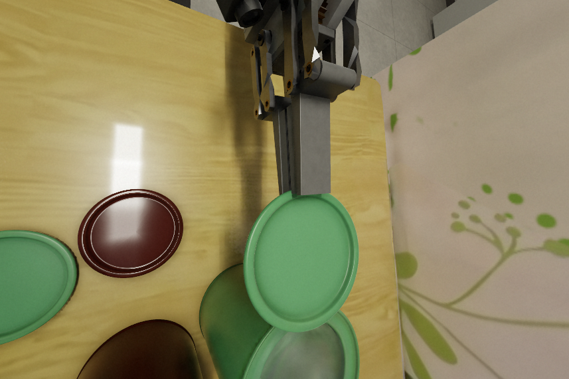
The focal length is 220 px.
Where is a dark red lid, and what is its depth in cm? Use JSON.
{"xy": [119, 247], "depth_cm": 21.7}
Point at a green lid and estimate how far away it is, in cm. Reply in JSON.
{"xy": [305, 289], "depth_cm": 14.0}
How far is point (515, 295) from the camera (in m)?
0.264
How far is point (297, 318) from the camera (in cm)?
13.4
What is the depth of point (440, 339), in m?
0.349
